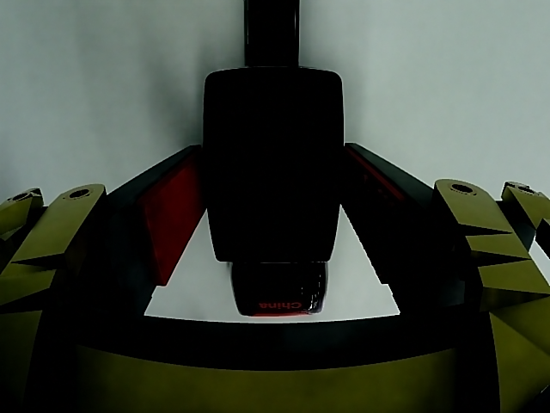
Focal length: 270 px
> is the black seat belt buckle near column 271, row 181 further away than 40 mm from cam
yes
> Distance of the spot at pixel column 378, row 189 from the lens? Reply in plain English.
It's 61 mm away.
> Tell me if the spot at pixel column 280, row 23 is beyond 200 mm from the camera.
no
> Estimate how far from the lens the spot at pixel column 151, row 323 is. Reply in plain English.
Looks like 22 mm.
